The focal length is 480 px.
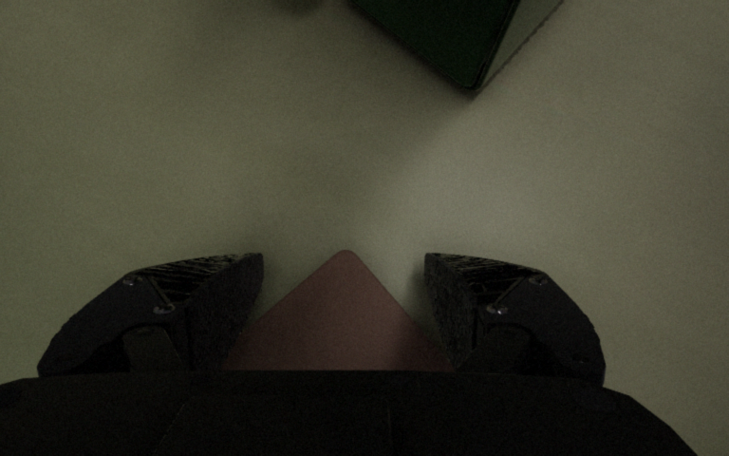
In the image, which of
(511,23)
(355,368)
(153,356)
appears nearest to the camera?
(153,356)

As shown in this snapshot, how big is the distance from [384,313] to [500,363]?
4.13 inches

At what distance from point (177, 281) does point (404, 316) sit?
0.305 feet

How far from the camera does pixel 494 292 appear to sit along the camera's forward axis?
12.2 centimetres

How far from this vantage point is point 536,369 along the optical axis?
3.73 inches

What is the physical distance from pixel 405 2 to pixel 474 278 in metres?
0.122

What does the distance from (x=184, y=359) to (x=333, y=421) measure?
3.11 inches

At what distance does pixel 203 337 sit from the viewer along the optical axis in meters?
0.123

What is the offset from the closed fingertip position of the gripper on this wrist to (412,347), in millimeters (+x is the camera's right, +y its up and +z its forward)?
(26, -33, -1)

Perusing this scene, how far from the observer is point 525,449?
0.152ft

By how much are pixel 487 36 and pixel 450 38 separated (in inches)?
0.82

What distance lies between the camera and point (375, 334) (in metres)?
0.190

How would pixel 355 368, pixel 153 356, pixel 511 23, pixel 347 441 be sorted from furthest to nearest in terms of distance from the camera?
pixel 355 368, pixel 511 23, pixel 153 356, pixel 347 441

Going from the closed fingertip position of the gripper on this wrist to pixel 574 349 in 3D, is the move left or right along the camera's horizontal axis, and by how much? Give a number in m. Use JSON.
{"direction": "right", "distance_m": 0.049}

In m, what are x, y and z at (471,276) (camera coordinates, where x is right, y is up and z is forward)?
(0.030, -0.014, 0.135)

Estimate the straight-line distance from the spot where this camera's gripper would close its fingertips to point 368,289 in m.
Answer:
0.016

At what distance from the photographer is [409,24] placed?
203mm

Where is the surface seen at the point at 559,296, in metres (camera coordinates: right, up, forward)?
(0.048, -0.017, 0.119)

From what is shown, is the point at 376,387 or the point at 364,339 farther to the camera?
the point at 364,339

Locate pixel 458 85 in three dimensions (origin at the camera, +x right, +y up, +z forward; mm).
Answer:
(42, 63, 212)

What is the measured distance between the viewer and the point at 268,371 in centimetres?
6.0

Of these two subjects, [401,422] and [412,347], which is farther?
[412,347]

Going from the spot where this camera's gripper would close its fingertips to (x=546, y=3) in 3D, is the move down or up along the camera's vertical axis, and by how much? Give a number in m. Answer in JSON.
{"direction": "up", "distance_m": 0.101}

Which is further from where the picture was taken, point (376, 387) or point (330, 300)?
point (330, 300)

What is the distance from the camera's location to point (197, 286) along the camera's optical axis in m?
0.128

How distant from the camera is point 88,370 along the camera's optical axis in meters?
0.091

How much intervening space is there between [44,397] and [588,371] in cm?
8.2
